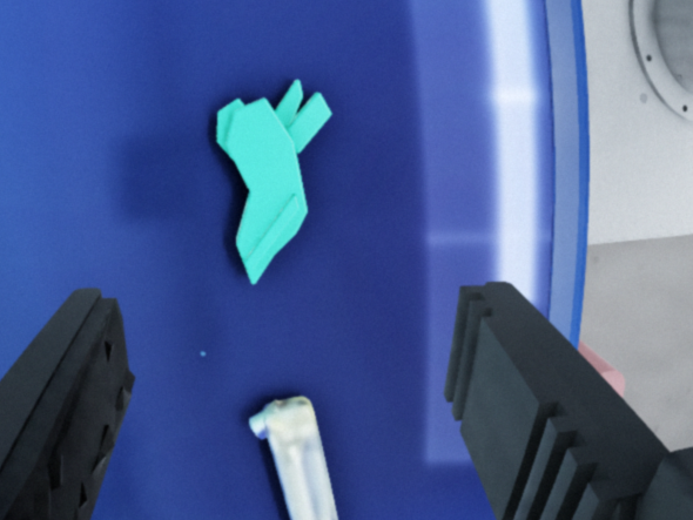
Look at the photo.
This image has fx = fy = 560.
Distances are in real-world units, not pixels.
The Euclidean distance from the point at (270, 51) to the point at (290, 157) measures 3 cm.
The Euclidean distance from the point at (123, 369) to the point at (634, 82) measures 71 cm.
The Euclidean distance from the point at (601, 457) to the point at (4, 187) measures 14 cm.
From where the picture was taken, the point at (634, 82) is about 61 cm away.
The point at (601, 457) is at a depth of 4 cm.
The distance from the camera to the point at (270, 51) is 13 cm.
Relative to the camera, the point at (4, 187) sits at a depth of 13 cm.
